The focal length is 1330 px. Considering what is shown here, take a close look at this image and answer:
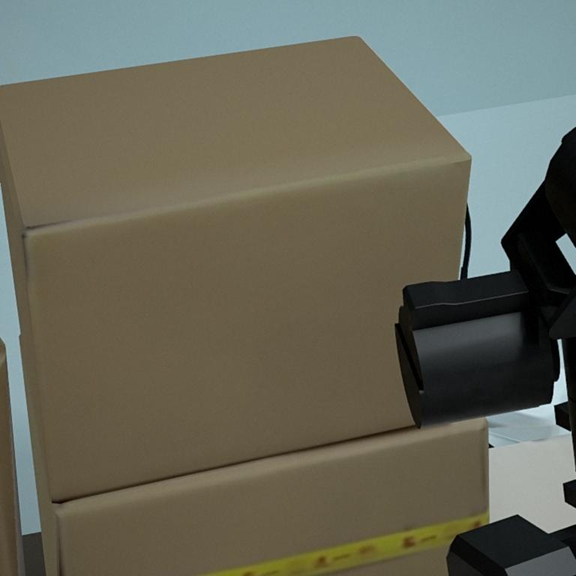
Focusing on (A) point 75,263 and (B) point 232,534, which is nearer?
(A) point 75,263

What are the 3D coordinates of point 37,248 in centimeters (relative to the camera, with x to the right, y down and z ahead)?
(-12.0, -1.9, 63.9)

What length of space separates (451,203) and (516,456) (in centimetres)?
35.2

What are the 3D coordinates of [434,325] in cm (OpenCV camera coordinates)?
(6.5, 1.7, 58.5)

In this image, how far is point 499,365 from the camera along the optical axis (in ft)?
1.907

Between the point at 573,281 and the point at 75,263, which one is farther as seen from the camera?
the point at 75,263

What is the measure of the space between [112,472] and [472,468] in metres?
0.223

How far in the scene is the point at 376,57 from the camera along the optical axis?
803mm

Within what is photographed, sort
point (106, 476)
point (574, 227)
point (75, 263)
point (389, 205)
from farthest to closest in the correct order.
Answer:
point (106, 476) > point (389, 205) > point (75, 263) > point (574, 227)

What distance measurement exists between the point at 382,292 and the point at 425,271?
0.088ft

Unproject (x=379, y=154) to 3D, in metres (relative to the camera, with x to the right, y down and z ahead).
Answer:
(0.048, -0.070, 0.695)

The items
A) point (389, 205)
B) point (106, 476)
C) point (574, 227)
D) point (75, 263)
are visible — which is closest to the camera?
point (574, 227)

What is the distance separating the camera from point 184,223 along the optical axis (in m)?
0.659

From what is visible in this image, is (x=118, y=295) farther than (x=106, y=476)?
No

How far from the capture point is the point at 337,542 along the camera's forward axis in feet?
2.644

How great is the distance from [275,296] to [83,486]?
155mm

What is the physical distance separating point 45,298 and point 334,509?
0.239 meters

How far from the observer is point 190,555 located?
77.9cm

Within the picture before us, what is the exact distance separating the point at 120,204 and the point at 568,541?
0.268 m

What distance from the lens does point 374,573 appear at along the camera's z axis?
824 millimetres

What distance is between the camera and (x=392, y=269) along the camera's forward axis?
722 mm

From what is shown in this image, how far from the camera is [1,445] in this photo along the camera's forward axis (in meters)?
0.689

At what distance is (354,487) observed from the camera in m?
0.794
